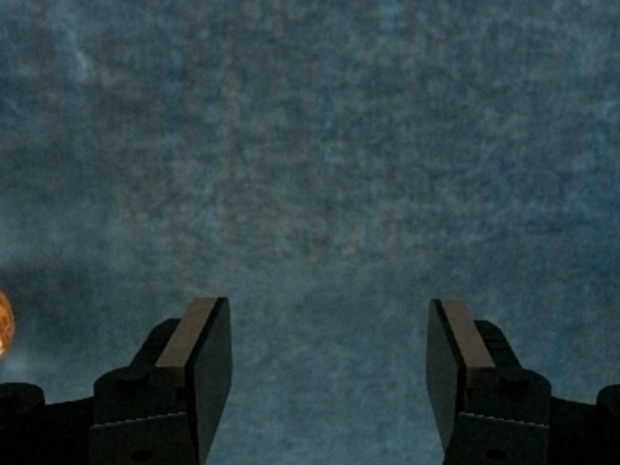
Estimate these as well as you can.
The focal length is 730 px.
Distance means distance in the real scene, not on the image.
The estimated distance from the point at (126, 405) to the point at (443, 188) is 35.5 cm.
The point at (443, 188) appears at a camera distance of 44.3 cm.
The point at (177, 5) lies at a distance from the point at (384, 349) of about 24.0 cm.
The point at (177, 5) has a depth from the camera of 41.0 cm.
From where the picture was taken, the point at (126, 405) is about 10.9 cm away.
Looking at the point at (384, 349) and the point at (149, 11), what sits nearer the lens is the point at (149, 11).
